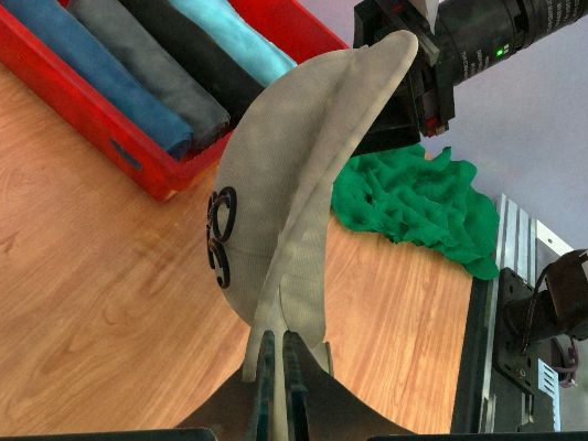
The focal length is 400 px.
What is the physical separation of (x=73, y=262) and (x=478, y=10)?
375 mm

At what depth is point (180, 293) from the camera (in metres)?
0.392

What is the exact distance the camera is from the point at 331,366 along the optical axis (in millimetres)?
238

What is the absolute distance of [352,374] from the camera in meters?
0.442

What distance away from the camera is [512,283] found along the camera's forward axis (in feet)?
2.181

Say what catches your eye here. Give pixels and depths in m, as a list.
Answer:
- red box (39, 63): 0.359 m

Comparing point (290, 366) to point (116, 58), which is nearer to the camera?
point (290, 366)

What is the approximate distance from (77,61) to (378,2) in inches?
11.61

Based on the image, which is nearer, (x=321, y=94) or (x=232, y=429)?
(x=232, y=429)

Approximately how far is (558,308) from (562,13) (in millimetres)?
389

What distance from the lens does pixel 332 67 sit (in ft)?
0.606

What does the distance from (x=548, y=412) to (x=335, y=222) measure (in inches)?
15.02

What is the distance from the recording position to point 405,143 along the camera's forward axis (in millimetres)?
330

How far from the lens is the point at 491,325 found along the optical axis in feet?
1.973

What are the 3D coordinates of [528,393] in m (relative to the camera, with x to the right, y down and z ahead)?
(0.314, 0.231, 0.555)

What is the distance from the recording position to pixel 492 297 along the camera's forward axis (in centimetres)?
63.9

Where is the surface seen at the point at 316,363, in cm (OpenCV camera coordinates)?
(0.6, 3.8, 10.6)
